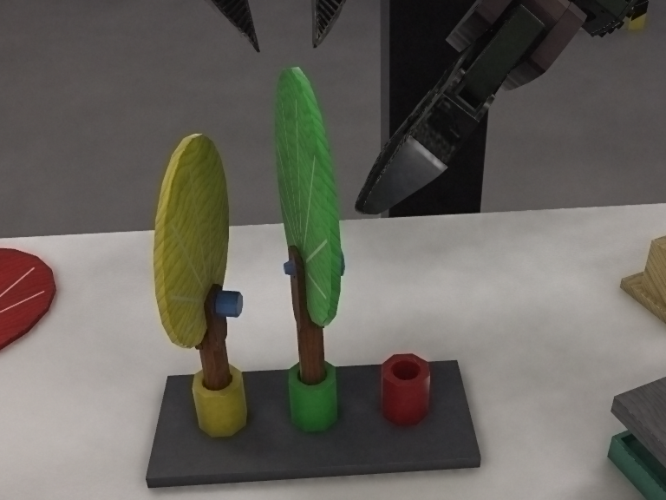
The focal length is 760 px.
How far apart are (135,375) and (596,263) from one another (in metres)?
0.42

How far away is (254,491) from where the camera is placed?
497mm

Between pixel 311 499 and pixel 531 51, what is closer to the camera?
pixel 531 51

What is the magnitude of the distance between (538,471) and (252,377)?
0.22 metres

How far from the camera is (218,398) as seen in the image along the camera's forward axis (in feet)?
1.65

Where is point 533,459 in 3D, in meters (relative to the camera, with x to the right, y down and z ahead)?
(0.136, 0.142, 0.508)

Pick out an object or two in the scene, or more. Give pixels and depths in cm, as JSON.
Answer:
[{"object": "brown wooden bar", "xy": [308, 375], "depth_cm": 50.7}, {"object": "green disc", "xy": [297, 149], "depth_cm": 42.6}, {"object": "yellow disc", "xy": [205, 199], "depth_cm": 45.7}, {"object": "stand", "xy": [414, 398], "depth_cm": 51.1}]

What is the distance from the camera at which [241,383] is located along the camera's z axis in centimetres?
51.8

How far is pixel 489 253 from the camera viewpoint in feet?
2.35

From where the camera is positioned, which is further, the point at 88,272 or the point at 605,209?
the point at 605,209

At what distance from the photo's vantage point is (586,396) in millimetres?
555

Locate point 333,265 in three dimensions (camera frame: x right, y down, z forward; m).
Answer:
(0.000, 0.008, 0.381)

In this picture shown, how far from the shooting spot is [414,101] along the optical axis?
1.10 m

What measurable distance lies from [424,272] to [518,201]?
1672 mm

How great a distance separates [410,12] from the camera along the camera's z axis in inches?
40.43

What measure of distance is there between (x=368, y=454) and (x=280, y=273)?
236mm

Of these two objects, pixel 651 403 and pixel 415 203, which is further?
pixel 415 203

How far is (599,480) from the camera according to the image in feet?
1.61
